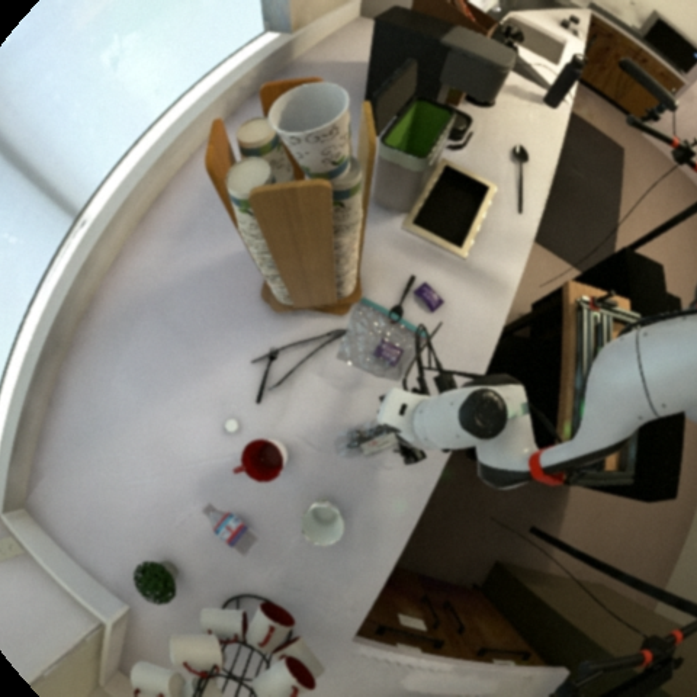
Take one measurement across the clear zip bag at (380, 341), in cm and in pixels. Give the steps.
Real size ≈ 12.3 cm
Opposite edges: (366, 371), (389, 322)
Apparent size = √((389 − 366)² + (371 − 322)²) = 54 px
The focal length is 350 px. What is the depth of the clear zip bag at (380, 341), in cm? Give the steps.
Depth = focal length × real size / apparent size = 350 × 12.3 / 54 = 79.7 cm
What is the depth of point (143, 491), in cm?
63.4
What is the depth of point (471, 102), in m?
0.996
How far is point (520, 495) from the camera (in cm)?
164.4
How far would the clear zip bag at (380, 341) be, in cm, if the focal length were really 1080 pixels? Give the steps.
Depth = focal length × real size / apparent size = 1080 × 12.3 / 54 = 246.0 cm
